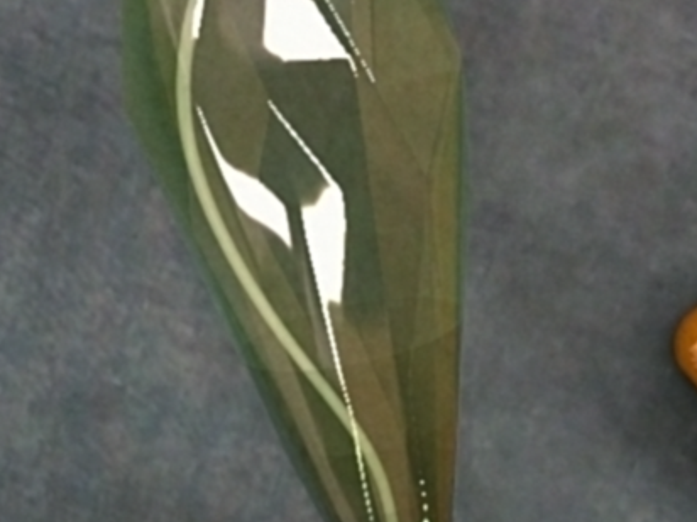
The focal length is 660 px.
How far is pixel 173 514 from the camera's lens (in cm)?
27.2

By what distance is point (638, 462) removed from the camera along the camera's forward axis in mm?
239

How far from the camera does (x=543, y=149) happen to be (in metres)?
0.245

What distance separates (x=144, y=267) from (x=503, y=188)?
141 millimetres

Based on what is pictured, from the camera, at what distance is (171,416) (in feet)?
0.891

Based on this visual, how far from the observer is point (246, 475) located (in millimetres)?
267

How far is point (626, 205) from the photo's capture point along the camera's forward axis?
240 mm

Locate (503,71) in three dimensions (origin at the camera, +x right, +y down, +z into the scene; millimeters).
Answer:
(59, -66, 248)

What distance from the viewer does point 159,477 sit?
0.273 meters

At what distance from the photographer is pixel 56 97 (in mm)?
277

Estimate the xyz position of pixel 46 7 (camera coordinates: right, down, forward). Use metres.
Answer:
(-0.106, -0.088, 0.277)
